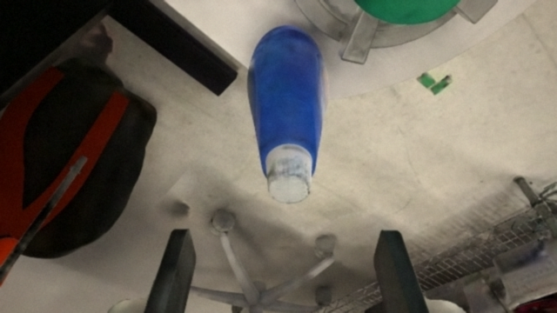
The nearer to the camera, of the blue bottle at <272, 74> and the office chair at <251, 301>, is the blue bottle.
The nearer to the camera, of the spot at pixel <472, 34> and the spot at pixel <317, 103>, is the spot at pixel <317, 103>.
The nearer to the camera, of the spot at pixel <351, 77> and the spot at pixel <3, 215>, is the spot at pixel <351, 77>.
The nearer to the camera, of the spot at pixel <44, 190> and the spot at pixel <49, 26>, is the spot at pixel <49, 26>.
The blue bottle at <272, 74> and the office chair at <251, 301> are 1.091m apart.
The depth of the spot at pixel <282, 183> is 0.152m.
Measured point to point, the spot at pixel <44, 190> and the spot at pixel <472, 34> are 0.574m apart.
